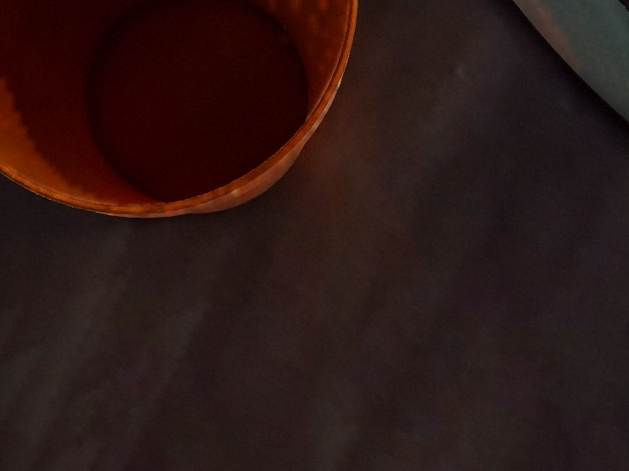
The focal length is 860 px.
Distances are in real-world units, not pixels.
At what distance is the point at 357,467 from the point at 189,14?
0.421 feet

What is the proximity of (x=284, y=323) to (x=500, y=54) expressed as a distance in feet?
0.305

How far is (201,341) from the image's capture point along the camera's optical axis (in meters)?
0.228

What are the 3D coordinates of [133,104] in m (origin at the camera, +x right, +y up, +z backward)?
(-0.048, 0.035, -0.229)

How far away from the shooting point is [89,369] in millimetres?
227

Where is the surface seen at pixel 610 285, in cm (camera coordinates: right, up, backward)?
(7.9, -1.3, -22.9)

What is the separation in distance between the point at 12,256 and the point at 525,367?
0.458ft

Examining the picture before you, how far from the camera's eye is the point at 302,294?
0.229m

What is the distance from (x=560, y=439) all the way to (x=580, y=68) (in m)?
0.098

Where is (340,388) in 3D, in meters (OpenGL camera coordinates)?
(0.007, -0.041, -0.227)

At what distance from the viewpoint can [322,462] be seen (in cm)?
22.6

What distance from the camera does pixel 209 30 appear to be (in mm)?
230

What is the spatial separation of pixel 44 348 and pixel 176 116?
0.071 metres

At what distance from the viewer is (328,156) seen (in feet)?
0.758

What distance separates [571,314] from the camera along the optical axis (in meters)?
0.228

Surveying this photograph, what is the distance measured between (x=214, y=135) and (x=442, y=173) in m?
0.062

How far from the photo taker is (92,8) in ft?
0.704

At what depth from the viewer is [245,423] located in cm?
22.6
